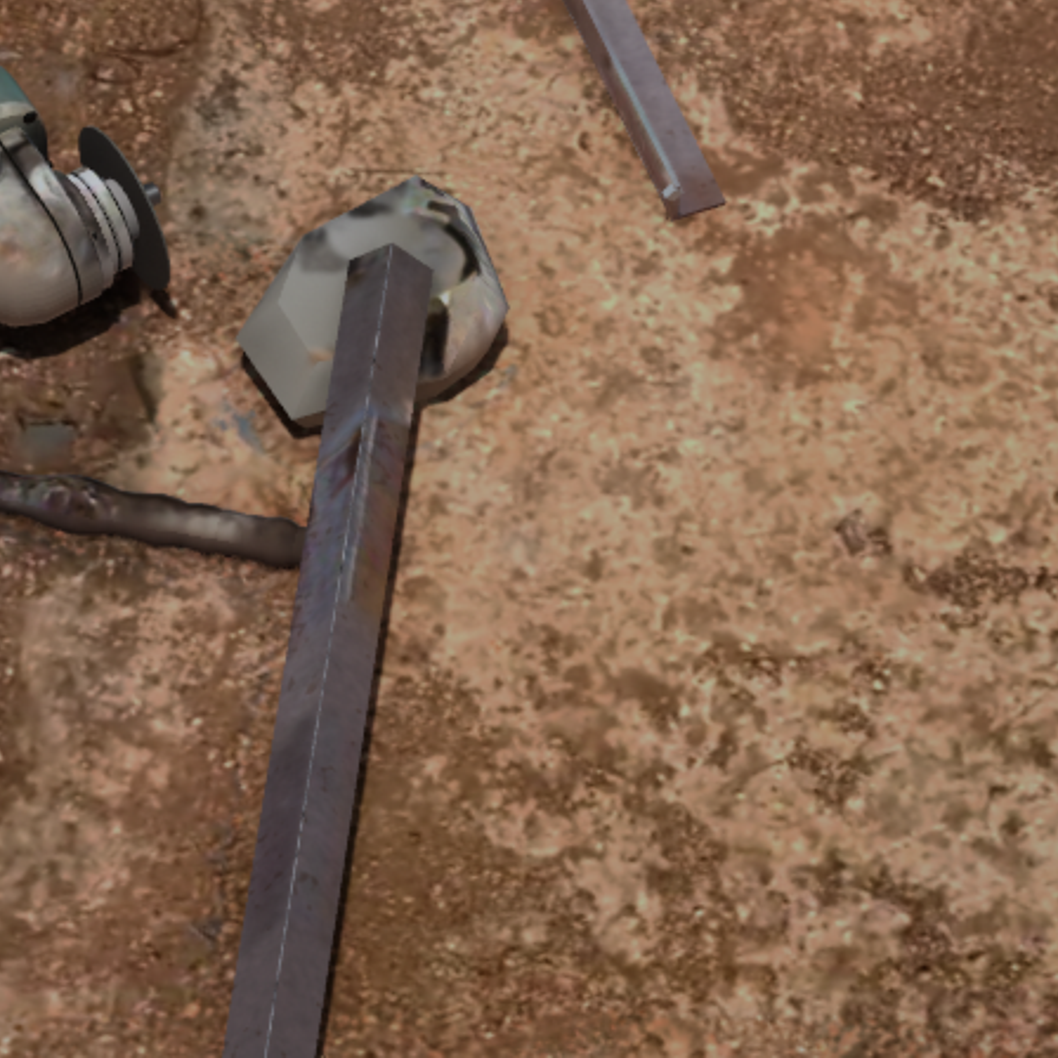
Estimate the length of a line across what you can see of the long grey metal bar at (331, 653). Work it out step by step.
Real span ~ 3.3 cm
Endpoints: (288, 647), (375, 661)
Span in the image = sqrt((375 - 288)**2 + (661 - 647)**2) = 88 px
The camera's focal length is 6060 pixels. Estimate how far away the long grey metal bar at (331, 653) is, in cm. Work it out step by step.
Distance = focal length * real span / span in the image = 6060 * 3.3 / 88 = 227.2 cm
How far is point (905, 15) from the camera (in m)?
2.519
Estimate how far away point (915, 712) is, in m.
2.333
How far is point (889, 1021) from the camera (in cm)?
225.9
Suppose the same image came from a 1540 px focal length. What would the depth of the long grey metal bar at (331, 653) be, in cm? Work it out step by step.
Distance = focal length * real span / span in the image = 1540 * 3.3 / 88 = 57.8 cm
